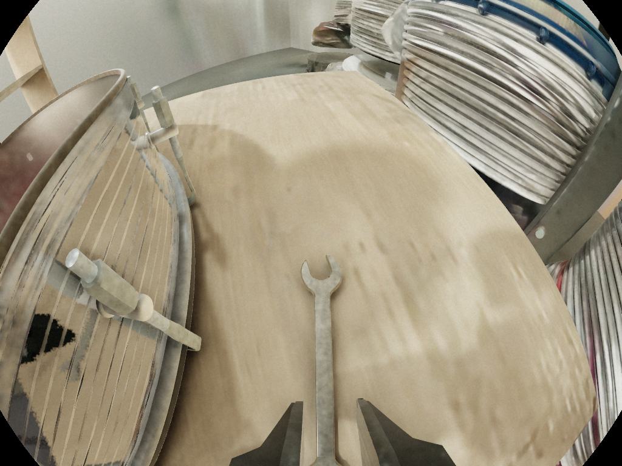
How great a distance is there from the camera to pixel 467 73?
7.43 inches

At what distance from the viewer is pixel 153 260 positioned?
8.1cm

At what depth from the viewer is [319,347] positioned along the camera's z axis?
0.092 meters

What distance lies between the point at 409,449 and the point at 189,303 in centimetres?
9.9

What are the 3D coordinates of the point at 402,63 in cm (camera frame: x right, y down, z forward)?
(13.5, -25.2, 28.8)

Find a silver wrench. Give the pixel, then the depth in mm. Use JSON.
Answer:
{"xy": [324, 378], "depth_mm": 84}

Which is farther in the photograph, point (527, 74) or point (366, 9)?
point (366, 9)

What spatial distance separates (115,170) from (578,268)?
1.385 feet

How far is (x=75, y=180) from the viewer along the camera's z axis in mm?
42

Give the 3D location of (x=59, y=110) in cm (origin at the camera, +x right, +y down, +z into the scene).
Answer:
(-23.9, -11.7, 12.5)

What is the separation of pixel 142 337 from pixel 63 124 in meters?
0.244

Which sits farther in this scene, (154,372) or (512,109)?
(512,109)

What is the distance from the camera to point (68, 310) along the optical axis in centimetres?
3.7

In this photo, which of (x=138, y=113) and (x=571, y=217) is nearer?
(x=138, y=113)

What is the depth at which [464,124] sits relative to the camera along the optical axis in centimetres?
23.0

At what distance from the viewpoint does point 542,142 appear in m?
0.173

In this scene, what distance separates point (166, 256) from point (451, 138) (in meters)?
0.313

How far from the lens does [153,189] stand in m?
0.092
